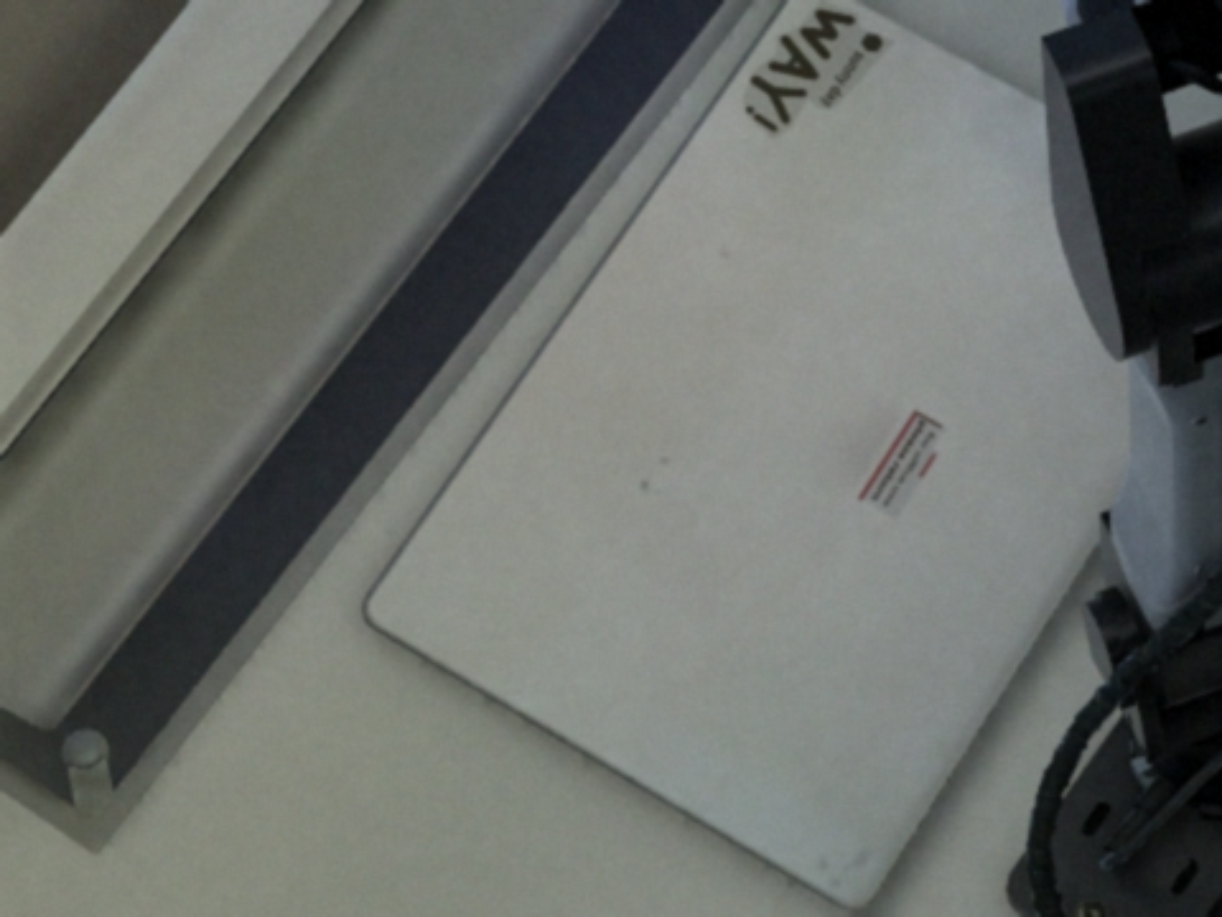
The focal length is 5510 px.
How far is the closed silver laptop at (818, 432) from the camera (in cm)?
222.2
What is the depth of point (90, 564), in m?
2.094
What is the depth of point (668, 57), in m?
2.311
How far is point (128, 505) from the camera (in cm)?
210.4
